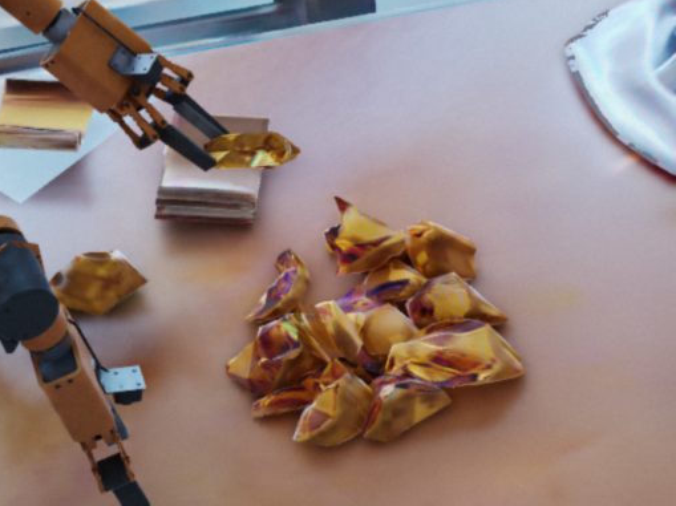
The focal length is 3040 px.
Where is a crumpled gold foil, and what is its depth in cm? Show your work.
Location: (245, 153)
Edges: (253, 133), (253, 167)
Span in the image = 167 - 133 = 34 px
Actual span ≈ 3.6 cm
Distance from the camera = focal length * actual span / span in the image = 3040 * 3.6 / 34 = 321.9 cm
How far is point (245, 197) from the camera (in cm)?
314.7
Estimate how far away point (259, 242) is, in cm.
315.7
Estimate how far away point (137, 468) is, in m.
2.95
